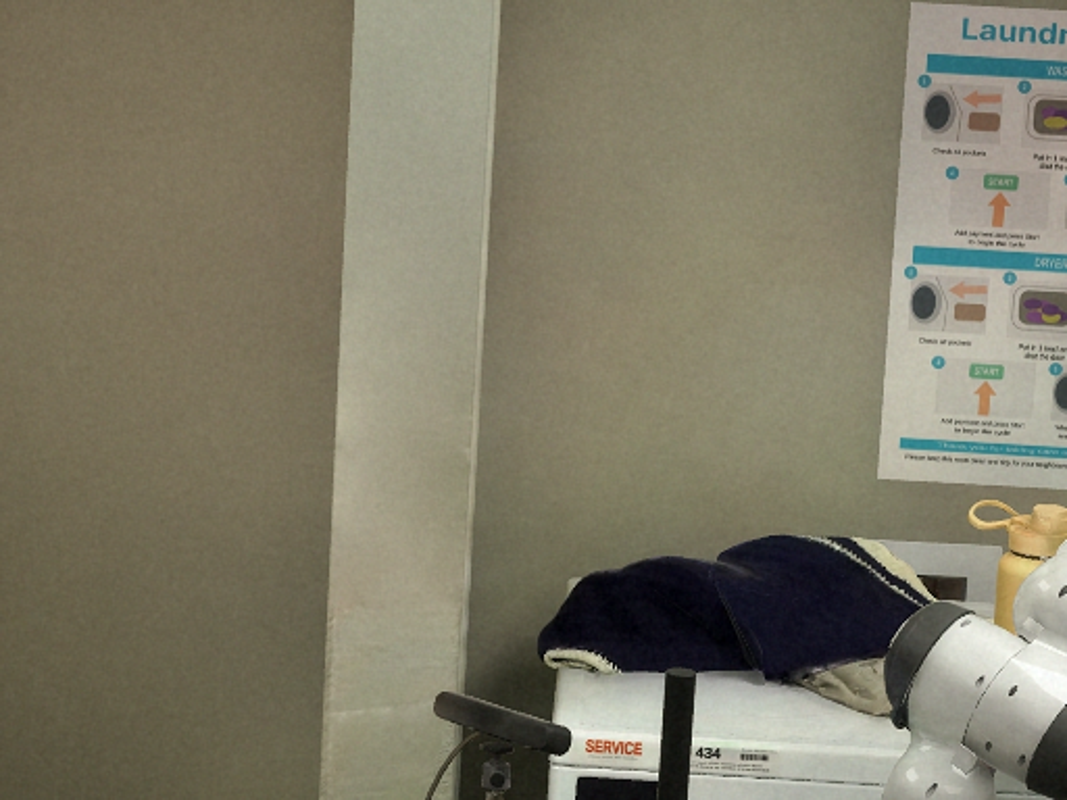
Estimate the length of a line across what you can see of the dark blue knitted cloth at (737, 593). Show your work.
Actual size ≈ 14.7 cm
Endpoints: (737, 544), (737, 670)
Size in pixels = 670 - 544 = 126 px
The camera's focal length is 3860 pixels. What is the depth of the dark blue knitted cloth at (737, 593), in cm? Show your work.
Depth = focal length × actual size / size in pixels = 3860 × 14.7 / 126 = 450.3 cm
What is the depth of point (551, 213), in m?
4.852
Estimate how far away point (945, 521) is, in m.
4.922
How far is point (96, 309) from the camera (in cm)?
489.5
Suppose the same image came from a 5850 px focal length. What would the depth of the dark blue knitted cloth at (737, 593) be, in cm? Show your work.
Depth = focal length × actual size / size in pixels = 5850 × 14.7 / 126 = 682.5 cm
